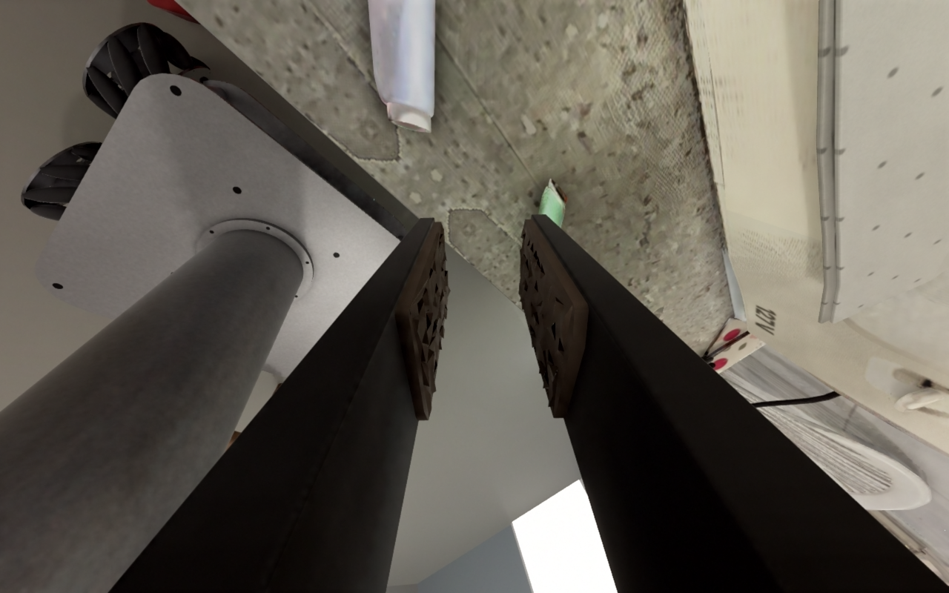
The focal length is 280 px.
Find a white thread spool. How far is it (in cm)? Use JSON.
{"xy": [414, 37], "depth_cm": 9.6}
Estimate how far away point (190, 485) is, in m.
0.238
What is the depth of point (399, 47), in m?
0.095
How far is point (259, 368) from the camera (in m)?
0.371
